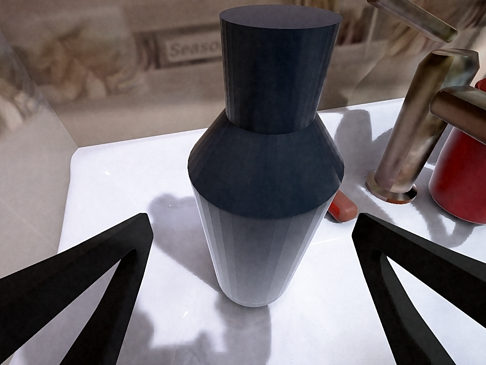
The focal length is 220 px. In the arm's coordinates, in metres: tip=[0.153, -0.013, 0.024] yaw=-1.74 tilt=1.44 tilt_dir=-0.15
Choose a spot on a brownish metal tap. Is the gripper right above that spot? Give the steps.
Brownish metal tap: pixel (433, 110)
Going straight down, the gripper lands at: (260, 306)
Error right in the picture ≈ 0.133 m
Error up in the picture ≈ 0.091 m
Picture right, in the arm's axes = (cos(yaw), sin(yaw)) = (cos(-1.74), sin(-1.74)) = (-0.168, -0.986)
Picture up, in the arm's axes = (-sin(yaw), cos(yaw)) = (0.986, -0.168)
Move = error right × picture right + error up × picture up = 0.133 × (-0.168, -0.986) + 0.091 × (0.986, -0.168) = (0.067, -0.146) m
Target = tip + move = (0.153, -0.013) + (0.067, -0.146) = (0.220, -0.159) m
Length of the move = √(0.067² + (-0.146)²) = 0.161 m
Lined up (within 0.02 m)? 0.161 ≥ 0.02, so no
